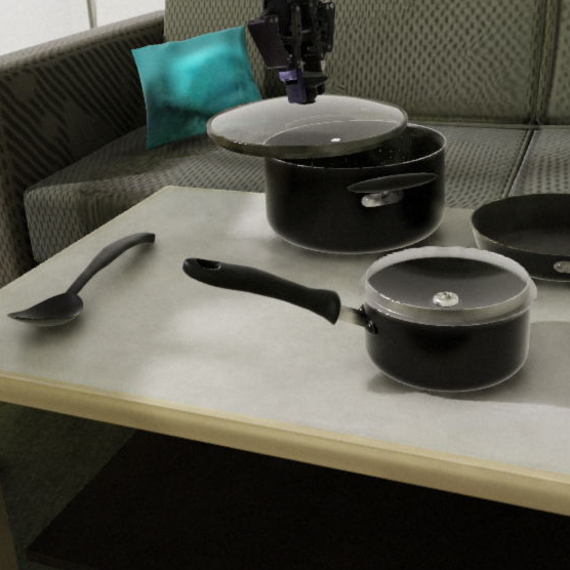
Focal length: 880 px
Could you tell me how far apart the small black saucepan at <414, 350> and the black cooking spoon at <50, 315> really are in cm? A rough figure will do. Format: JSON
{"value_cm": 40}
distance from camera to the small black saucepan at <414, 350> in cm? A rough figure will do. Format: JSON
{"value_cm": 73}
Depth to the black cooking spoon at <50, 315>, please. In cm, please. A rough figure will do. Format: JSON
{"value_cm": 92}
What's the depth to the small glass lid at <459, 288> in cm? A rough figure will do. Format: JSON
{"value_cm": 81}
